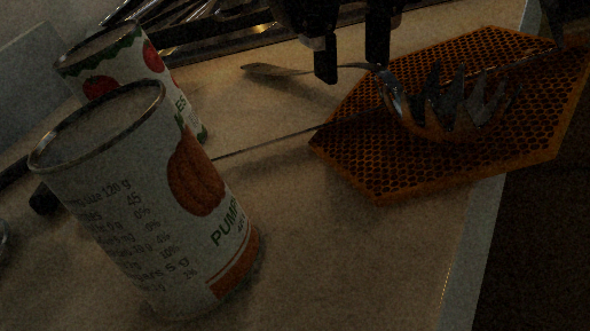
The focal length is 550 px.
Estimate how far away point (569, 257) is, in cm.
46.3
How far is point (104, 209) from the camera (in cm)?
26.4
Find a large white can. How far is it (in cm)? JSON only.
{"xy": [177, 214], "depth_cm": 27.6}
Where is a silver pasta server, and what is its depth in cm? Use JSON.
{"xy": [472, 110], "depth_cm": 33.1}
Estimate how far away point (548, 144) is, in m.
0.291
